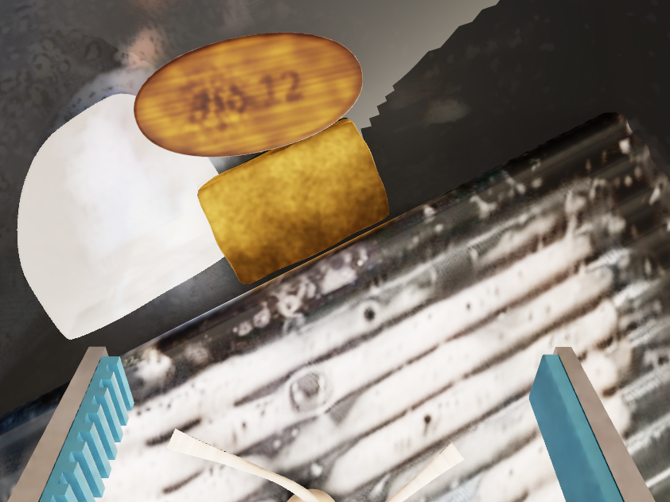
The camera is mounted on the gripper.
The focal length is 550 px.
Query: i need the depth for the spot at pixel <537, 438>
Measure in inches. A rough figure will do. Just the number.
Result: 11
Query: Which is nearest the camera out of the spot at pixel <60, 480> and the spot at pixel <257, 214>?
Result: spot at pixel <60, 480>
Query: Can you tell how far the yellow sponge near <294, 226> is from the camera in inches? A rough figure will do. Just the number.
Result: 14
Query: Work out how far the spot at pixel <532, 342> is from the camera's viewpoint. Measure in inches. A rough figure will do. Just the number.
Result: 11
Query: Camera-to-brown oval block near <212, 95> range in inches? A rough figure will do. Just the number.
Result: 12
